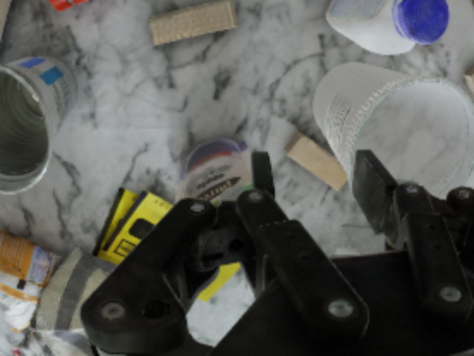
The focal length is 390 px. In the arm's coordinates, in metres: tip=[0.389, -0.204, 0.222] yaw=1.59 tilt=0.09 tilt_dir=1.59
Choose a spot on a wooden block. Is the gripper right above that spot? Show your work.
Wooden block: pixel (158, 28)
Where the gripper would land: (247, 71)
Error right in the picture ≈ -0.081 m
Error up in the picture ≈ 0.046 m
Picture right, in the arm's axes = (cos(yaw), sin(yaw)) = (cos(1.59), sin(1.59)) = (-0.019, 1.000)
Picture up, in the arm's axes = (-sin(yaw), cos(yaw)) = (-1.000, -0.019)
Move = error right × picture right + error up × picture up = -0.081 × (-0.019, 1.000) + 0.046 × (-1.000, -0.019) = (-0.044, -0.082) m
Target = tip + move = (0.389, -0.204) + (-0.044, -0.082) = (0.345, -0.286) m
Distance to move = √((-0.044)² + (-0.082)²) = 0.093 m
Lined up (within 0.02 m)? 0.093 ≥ 0.02, so no
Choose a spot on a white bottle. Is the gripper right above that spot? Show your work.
White bottle: pixel (354, 14)
Where the gripper would land: (247, 71)
Error right in the picture ≈ 0.075 m
Error up in the picture ≈ 0.060 m
Picture right, in the arm's axes = (cos(yaw), sin(yaw)) = (cos(1.59), sin(1.59)) = (-0.019, 1.000)
Picture up, in the arm's axes = (-sin(yaw), cos(yaw)) = (-1.000, -0.019)
Move = error right × picture right + error up × picture up = 0.075 × (-0.019, 1.000) + 0.060 × (-1.000, -0.019) = (-0.061, 0.074) m
Target = tip + move = (0.389, -0.204) + (-0.061, 0.074) = (0.328, -0.130) m
Distance to move = √((-0.061)² + 0.074²) = 0.096 m
Lined up (within 0.02 m)? 0.096 ≥ 0.02, so no
